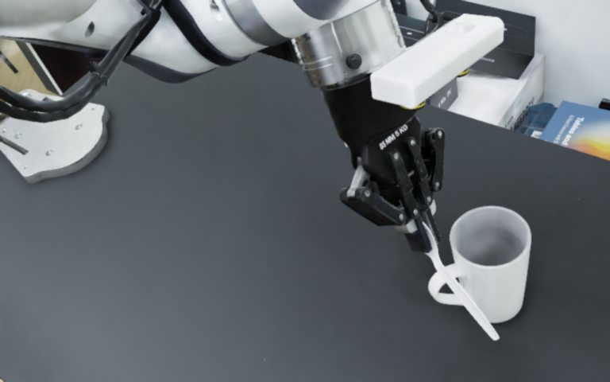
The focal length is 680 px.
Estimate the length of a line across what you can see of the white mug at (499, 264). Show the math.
Real span ≈ 8.0 cm
Opposite edges: (453, 258), (527, 269)
Span in the image = √((527 - 453)² + (269 - 258)²) = 75 px
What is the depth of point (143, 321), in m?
0.935
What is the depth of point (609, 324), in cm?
78.2
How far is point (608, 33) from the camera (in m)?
1.276
